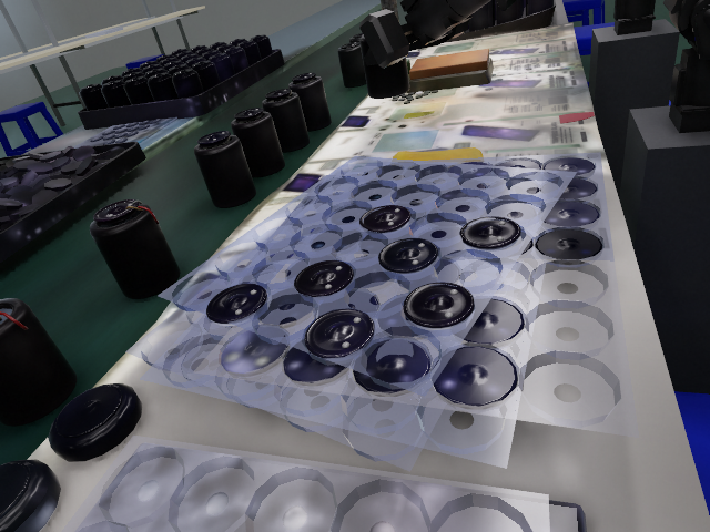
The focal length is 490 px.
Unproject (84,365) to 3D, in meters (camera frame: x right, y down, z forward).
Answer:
(-0.246, 0.090, 0.446)

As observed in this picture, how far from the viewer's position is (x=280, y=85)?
131.3cm

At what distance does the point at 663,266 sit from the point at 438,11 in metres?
0.427

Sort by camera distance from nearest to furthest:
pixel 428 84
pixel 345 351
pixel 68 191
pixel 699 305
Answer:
pixel 345 351 < pixel 699 305 < pixel 68 191 < pixel 428 84

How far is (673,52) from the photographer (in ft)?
3.139

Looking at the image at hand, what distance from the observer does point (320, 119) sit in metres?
0.901

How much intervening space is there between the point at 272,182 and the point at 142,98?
601 mm

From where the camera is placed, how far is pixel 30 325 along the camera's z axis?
0.381m

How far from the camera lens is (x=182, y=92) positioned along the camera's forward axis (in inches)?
42.80

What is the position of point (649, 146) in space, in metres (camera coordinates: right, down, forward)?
(0.333, -0.135, 0.554)

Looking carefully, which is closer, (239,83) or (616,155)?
(616,155)

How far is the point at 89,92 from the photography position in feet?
3.814

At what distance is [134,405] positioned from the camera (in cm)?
34.0

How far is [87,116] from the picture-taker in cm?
118.1

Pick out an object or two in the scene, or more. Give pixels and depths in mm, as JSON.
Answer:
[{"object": "black cylinder", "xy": [125, 242], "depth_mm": 486}, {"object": "clear tray", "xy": [419, 175], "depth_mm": 494}, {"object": "black cylinders", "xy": [239, 55], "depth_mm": 1257}]

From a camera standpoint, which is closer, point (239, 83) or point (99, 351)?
point (99, 351)

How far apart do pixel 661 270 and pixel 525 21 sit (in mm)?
820

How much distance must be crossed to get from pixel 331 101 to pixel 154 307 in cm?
71.3
